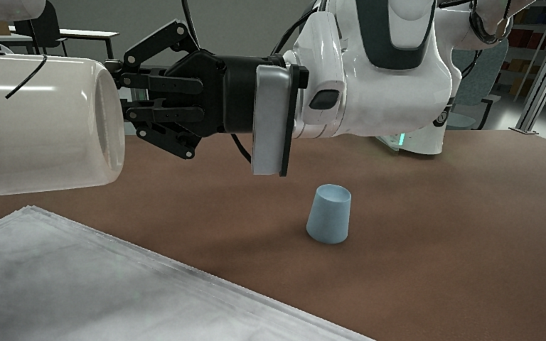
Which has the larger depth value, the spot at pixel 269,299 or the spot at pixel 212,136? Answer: the spot at pixel 212,136
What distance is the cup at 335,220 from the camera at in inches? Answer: approximately 19 inches
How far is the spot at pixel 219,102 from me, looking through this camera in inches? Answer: approximately 11 inches
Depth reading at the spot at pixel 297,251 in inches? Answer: approximately 19 inches
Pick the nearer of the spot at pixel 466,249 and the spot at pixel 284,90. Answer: the spot at pixel 284,90
